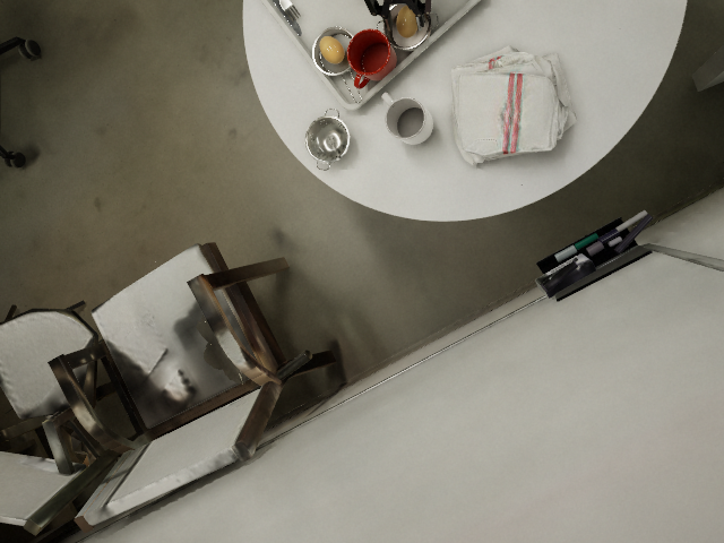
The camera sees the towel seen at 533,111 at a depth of 121 centimeters.
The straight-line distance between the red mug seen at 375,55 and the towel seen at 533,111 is 36 centimeters.
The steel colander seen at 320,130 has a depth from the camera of 139 centimeters.
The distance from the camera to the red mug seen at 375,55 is 135 centimeters.
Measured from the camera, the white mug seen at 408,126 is 134 centimeters away.
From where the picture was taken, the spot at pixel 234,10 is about 220 centimeters away.
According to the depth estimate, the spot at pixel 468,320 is 201 centimeters from the camera.
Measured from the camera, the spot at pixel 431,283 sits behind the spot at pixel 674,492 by 175 centimeters.
